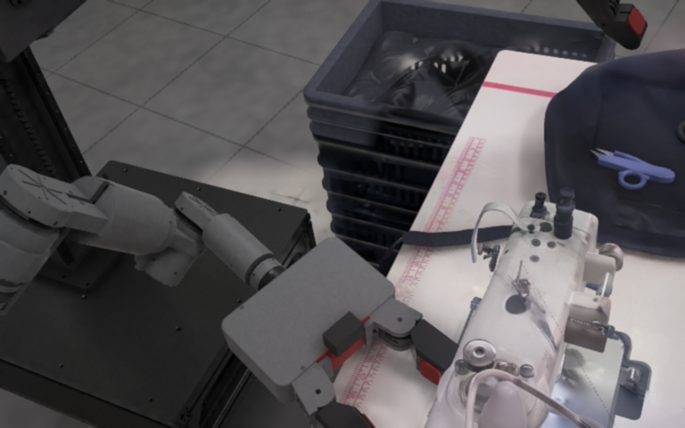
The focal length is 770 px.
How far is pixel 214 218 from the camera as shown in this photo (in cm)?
95.4

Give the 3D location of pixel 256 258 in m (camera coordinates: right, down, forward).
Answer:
(-0.101, 0.052, 0.912)

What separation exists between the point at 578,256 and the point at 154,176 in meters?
1.205

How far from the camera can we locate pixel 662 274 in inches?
37.03

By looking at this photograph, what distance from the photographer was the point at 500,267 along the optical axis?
27.60 inches

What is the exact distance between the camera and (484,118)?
117.9 cm

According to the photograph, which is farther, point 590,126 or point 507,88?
point 507,88

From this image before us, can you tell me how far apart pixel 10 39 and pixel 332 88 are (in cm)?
84.2

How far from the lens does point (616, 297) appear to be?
925 mm

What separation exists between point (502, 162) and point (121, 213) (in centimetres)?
55.2

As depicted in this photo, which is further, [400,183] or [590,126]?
[400,183]

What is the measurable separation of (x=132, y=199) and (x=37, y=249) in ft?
0.434

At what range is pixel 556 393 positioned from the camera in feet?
2.778

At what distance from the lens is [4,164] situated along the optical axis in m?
1.302

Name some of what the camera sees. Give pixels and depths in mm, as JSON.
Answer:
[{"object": "white sewing machine", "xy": [554, 256], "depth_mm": 701}, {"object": "dark strap", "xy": [466, 234], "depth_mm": 1010}, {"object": "purple thread snips", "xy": [661, 175], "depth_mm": 1033}, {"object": "silver metallic disc", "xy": [481, 355], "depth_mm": 600}]

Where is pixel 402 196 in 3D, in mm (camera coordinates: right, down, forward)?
(131, -38, 1688)

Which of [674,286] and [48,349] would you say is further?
[48,349]

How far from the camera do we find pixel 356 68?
176.5 cm
